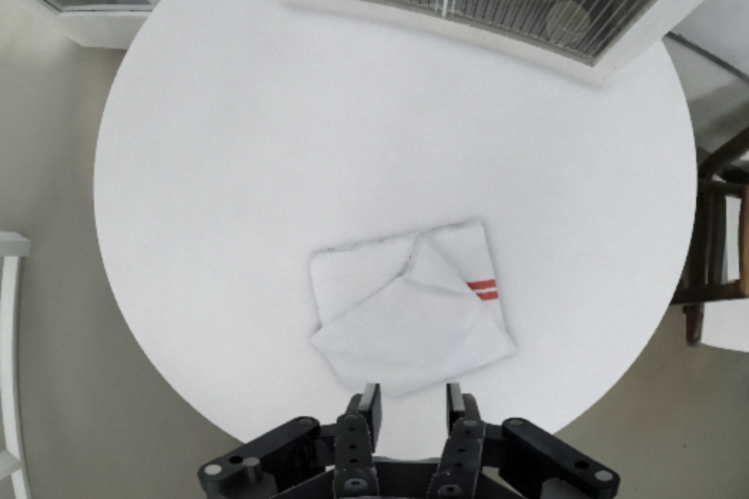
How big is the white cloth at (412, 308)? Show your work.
Real size ≈ 23.4 cm
Edge pixels: (311, 336), (496, 286)
Size in pixels = √((496 - 311)² + (336 - 286)²) = 192 px
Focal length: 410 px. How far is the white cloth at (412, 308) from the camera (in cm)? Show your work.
Depth = focal length × real size / size in pixels = 410 × 23.4 / 192 = 50.0 cm
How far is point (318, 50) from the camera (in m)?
0.493
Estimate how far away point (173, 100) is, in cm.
48.5
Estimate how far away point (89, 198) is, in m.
1.180
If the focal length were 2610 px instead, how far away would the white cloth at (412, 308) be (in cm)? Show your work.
Depth = focal length × real size / size in pixels = 2610 × 23.4 / 192 = 318.1 cm
